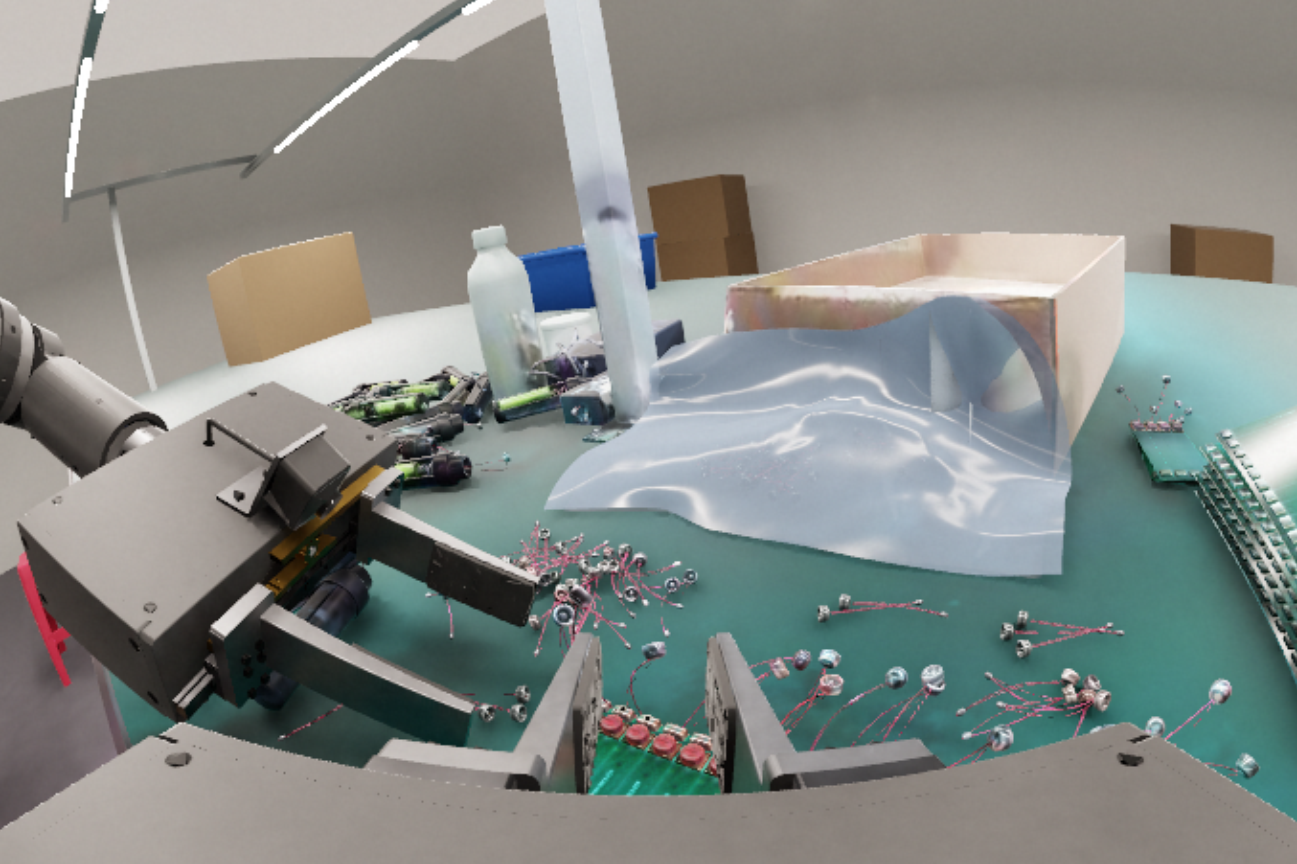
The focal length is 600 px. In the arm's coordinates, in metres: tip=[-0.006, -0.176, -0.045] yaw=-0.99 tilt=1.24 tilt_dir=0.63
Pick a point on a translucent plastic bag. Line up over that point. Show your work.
Translucent plastic bag: pixel (953, 464)
Spot straight below the gripper: (677, 779)
Gap right in the picture ≈ 0.167 m
Gap up in the picture ≈ 0.160 m
Picture right, in the arm's axes = (cos(yaw), sin(yaw)) = (cos(-0.99), sin(-0.99)) = (0.549, -0.836)
Picture up, in the arm's axes = (-sin(yaw), cos(yaw)) = (0.836, 0.549)
Move = gap right × picture right + gap up × picture up = 0.167 × (0.549, -0.836) + 0.160 × (0.836, 0.549) = (0.225, -0.052) m
Target = tip + move = (-0.006, -0.176) + (0.225, -0.052) = (0.219, -0.228) m
Length of the move = √(0.225² + (-0.052)²) = 0.231 m
Lined up to begin with (within 0.02 m)? 0.231 ≥ 0.02, so no
